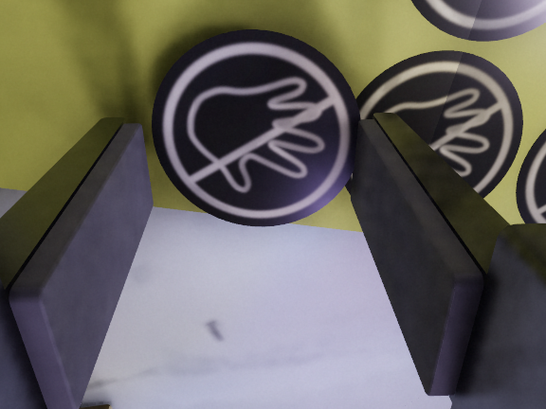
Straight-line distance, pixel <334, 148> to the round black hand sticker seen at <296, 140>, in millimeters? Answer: About 7 mm apart.
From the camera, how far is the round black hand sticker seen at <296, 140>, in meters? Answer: It's about 0.089 m away.
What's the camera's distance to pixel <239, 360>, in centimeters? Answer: 14.2 cm from the camera.
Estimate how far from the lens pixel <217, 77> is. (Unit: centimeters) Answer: Pixel <217, 77> sits about 8.4 cm away.
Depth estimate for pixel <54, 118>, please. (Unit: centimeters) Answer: Its depth is about 9.5 cm.
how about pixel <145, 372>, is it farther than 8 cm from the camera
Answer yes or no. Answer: Yes
